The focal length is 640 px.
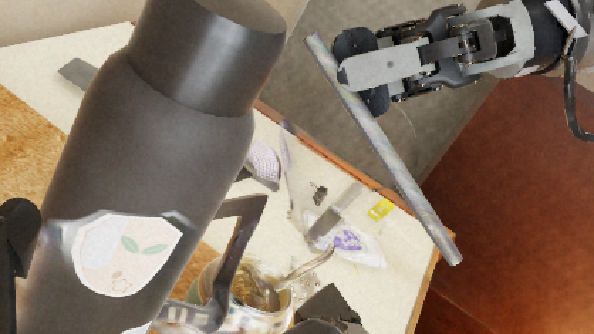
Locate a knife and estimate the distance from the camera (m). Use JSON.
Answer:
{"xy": [328, 223], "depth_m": 0.803}

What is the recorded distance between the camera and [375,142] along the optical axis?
0.411m

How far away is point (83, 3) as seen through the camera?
0.940 metres

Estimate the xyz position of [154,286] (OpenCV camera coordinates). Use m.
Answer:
(-0.083, 0.069, 0.366)

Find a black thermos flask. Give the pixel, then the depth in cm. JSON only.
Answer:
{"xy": [175, 164], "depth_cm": 31.4}

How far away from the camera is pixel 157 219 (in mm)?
331

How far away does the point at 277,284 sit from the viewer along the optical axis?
0.518m

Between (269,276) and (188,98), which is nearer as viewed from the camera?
(188,98)

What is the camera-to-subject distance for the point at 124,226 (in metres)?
0.331

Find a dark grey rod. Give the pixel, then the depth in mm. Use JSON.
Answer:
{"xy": [324, 60], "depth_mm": 398}

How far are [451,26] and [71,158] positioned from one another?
0.783 feet

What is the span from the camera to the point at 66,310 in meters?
0.360

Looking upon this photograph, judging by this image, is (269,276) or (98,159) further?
(269,276)

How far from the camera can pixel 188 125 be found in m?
0.310

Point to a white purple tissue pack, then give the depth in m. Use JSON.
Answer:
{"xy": [360, 250], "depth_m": 0.783}

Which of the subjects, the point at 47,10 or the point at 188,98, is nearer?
the point at 188,98

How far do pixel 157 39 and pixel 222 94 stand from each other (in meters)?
0.041

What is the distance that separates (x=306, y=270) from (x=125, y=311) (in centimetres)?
17.9

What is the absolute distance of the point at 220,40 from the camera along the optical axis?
0.294 m

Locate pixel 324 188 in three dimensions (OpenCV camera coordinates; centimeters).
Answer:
(3.6, 2.9, 88.3)

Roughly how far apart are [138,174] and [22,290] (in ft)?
0.416
